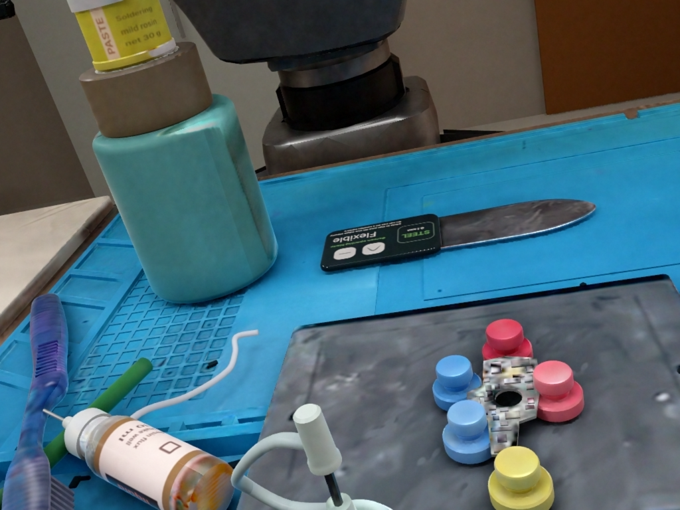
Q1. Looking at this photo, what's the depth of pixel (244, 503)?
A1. Depth: 0.183 metres.

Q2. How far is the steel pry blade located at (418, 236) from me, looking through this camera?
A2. Depth: 0.310 metres.

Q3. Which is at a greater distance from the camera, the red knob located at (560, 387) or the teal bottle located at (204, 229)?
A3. I'd go with the teal bottle.

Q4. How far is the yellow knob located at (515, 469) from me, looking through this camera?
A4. I'd estimate 0.156 metres.

